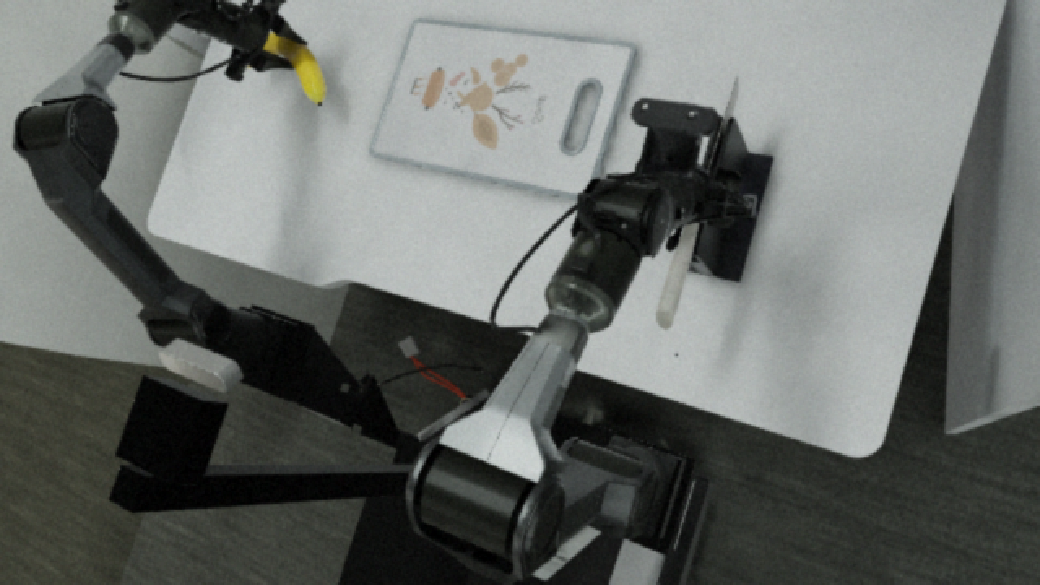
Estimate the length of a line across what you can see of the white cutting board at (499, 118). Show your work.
True span ≈ 22.6 cm
Endpoints: (486, 181), (518, 29)
Apparent span = √((518 − 486)² + (181 − 29)²) = 155 px
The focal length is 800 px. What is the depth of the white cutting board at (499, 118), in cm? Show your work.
Distance = focal length × true span / apparent span = 800 × 22.6 / 155 = 116.6 cm
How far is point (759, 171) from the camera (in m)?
0.963
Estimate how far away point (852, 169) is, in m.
0.927
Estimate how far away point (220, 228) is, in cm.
130.2
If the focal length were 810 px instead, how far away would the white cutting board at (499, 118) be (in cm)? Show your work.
Distance = focal length × true span / apparent span = 810 × 22.6 / 155 = 118.1 cm
